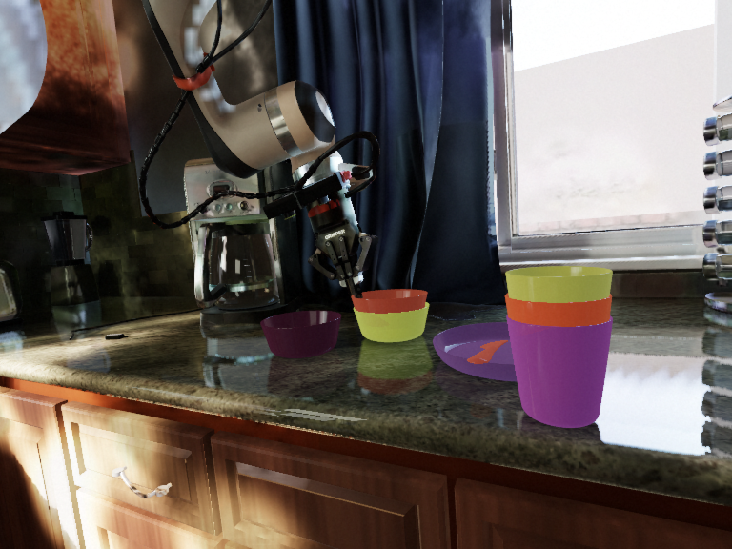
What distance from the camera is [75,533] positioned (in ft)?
2.067

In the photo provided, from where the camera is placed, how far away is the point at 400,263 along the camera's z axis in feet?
2.885

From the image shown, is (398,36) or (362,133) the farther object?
(398,36)

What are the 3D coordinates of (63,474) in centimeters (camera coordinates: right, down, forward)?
(-50.2, 32.9, 61.9)

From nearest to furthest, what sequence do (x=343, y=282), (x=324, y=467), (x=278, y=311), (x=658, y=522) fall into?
(x=658, y=522), (x=324, y=467), (x=343, y=282), (x=278, y=311)

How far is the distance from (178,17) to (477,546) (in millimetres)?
615

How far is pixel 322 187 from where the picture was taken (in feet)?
1.778

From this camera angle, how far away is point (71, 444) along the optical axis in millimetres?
597

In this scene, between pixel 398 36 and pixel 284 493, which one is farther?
pixel 398 36

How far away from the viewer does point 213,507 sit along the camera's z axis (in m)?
0.488

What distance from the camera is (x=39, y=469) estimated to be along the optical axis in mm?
652

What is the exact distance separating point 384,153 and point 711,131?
57.6 centimetres

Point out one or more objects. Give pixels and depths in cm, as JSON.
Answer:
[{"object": "purple cup", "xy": [559, 383], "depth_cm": 30.7}, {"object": "drawer", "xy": [185, 477], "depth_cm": 50.0}, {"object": "red-orange bowl", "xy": [380, 300], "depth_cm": 56.5}, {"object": "yellow cup", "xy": [538, 288], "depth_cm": 30.2}]

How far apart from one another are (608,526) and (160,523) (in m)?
0.548

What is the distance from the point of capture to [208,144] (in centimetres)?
54.0

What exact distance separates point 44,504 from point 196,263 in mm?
500

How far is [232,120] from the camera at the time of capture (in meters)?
0.532

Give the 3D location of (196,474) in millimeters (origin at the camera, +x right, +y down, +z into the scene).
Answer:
(-217, 254, 488)
